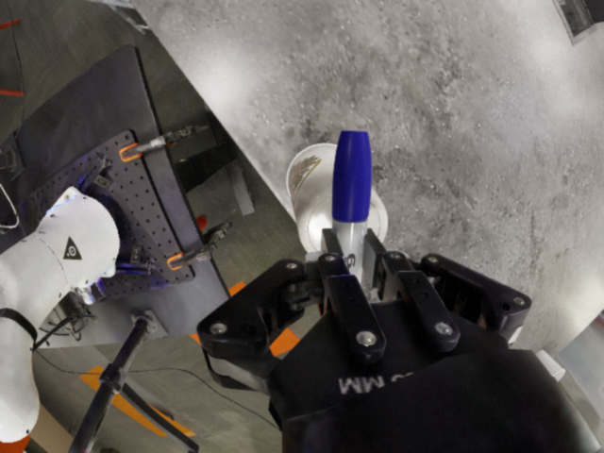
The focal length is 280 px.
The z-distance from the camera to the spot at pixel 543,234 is 37 cm.
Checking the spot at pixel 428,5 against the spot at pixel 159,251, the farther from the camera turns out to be the spot at pixel 159,251.
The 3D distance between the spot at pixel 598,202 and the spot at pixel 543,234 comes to 20 cm.
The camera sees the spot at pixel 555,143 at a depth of 31 cm.
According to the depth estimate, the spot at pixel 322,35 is 27 cm from the camera.
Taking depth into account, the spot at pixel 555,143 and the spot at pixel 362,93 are 34 cm apart.
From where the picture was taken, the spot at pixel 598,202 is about 35 cm away.
